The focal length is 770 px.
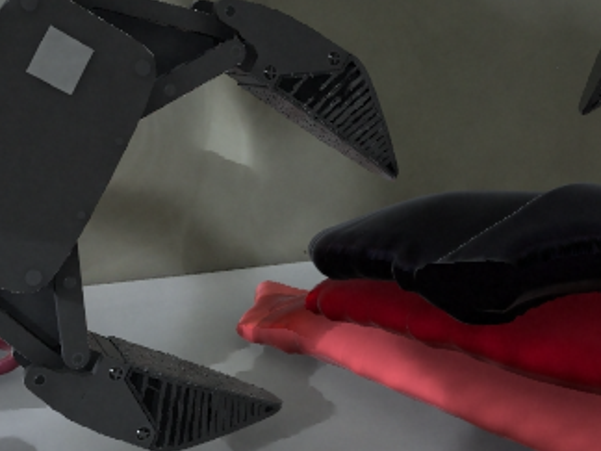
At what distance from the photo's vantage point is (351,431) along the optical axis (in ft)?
1.033

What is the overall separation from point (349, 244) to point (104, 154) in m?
0.170

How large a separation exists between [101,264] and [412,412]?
0.836ft

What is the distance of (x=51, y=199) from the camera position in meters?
0.215

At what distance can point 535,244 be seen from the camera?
296 mm

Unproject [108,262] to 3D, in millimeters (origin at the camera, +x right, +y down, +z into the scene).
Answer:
(-125, 24, 503)

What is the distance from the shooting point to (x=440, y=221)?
1.166 ft

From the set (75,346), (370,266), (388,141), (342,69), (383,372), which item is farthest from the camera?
(370,266)

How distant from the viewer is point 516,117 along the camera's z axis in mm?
540

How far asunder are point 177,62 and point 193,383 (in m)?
0.108

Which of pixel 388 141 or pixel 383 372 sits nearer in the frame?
pixel 388 141

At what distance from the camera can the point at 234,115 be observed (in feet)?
1.672

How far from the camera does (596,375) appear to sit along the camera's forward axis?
0.882 ft

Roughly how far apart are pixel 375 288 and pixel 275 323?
2.18 inches

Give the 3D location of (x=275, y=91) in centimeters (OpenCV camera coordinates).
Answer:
(-0.8, -4.4, 25.6)

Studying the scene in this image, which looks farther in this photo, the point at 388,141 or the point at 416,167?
the point at 416,167

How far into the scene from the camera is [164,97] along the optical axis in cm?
23.8
